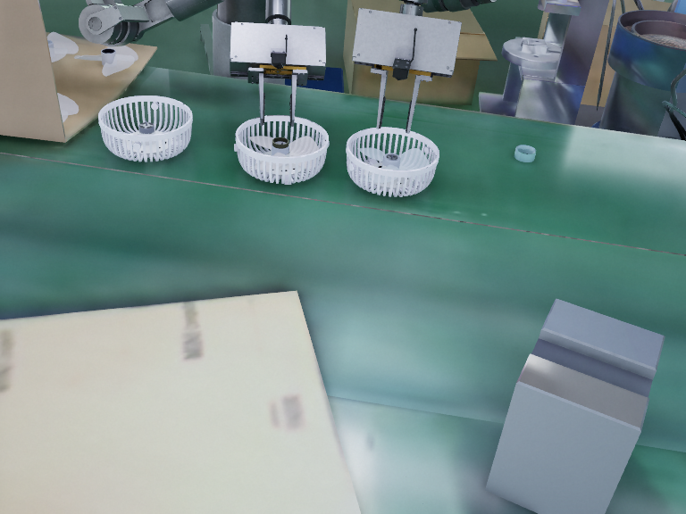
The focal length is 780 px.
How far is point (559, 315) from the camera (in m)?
0.834
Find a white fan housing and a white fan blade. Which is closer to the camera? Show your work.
White fan housing: pixel (362, 171), depth ≈ 129.3 cm
White fan blade: pixel (119, 59), depth ≈ 162.4 cm
Compare the depths: 129.3 < 162.4
Closer to the camera: white fan housing
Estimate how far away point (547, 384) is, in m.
0.747
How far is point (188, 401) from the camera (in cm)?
90.5
